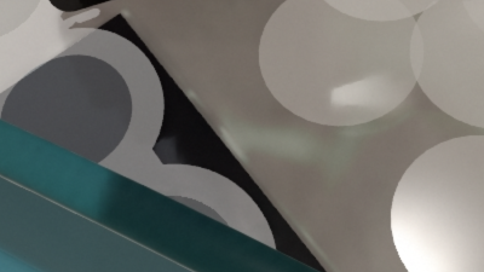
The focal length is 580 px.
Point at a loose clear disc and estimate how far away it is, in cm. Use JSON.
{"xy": [338, 61], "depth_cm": 21.8}
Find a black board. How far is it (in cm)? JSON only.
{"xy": [186, 137], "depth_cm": 21.3}
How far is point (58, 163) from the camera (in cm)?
12.0
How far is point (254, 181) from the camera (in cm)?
20.6
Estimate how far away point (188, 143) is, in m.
0.213
